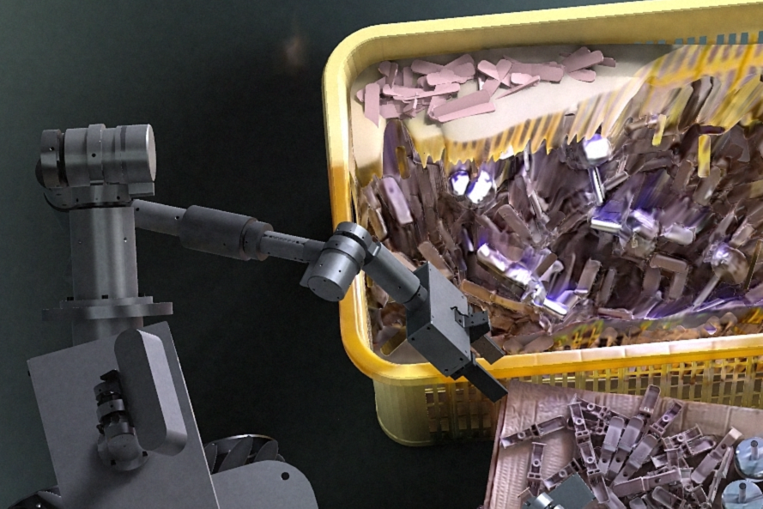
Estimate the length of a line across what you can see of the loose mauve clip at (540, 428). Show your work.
Real size ≈ 10.0 cm
Endpoints: (502, 442), (566, 420)
Size in the image = √((566 − 502)² + (442 − 420)²) = 68 px
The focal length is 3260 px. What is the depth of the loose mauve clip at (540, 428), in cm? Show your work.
Depth = focal length × real size / size in the image = 3260 × 10.0 / 68 = 479.4 cm
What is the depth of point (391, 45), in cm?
502.5
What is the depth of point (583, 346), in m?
4.957
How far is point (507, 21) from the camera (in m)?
5.004
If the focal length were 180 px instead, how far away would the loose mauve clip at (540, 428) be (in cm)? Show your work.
Depth = focal length × real size / size in the image = 180 × 10.0 / 68 = 26.5 cm
